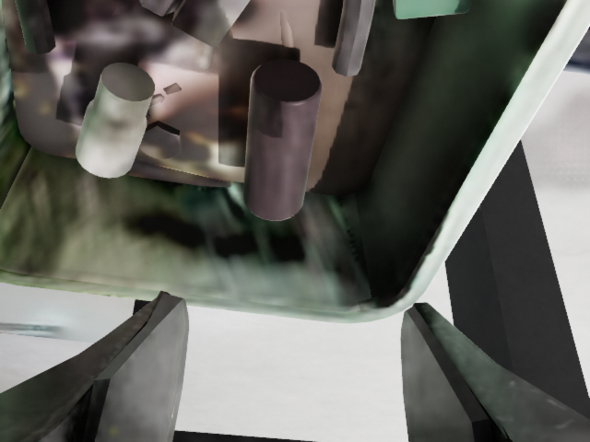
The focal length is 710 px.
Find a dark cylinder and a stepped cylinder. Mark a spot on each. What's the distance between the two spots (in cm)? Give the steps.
Dark cylinder: at (289, 86), depth ≈ 17.3 cm
Stepped cylinder: at (101, 129), depth ≈ 18.1 cm
Offset across the image ≈ 4.9 cm
Depth offset = 18.1 - 17.3 = 0.8 cm
Total distance = sqrt(offset across the image^2 + depth offset^2) = sqrt(4.9^2 + 0.8^2) = 5.0 cm
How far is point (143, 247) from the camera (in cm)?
20.5
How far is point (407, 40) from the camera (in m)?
0.18
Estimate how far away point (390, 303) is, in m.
0.20
